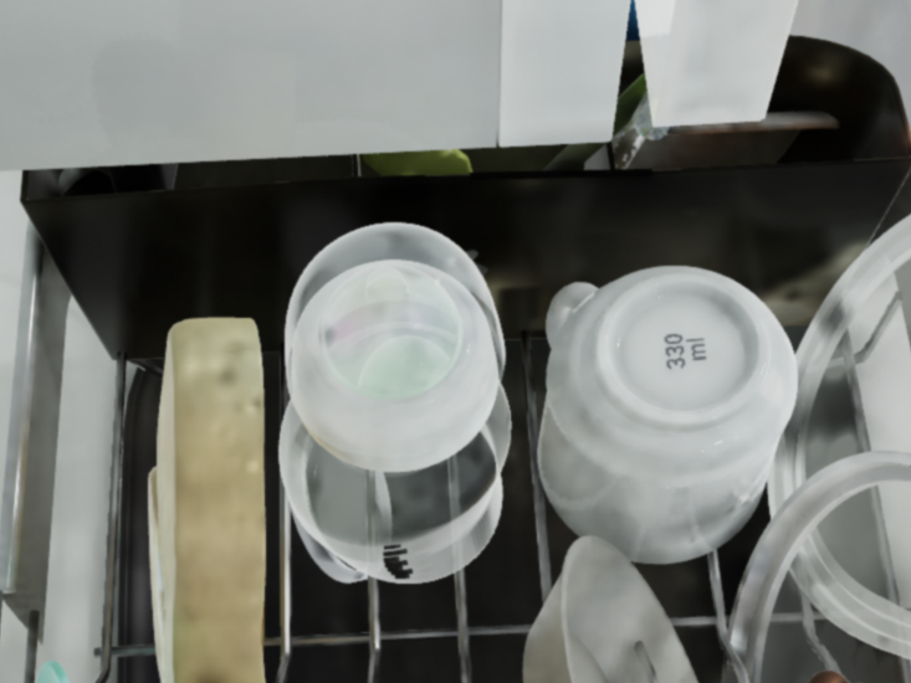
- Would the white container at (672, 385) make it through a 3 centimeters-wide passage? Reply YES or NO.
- NO.
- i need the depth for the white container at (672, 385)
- Close to 47.8 centimeters.
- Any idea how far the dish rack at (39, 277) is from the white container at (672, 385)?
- They're about 21.7 centimeters apart.
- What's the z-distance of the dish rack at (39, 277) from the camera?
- Estimated at 52.2 centimeters.
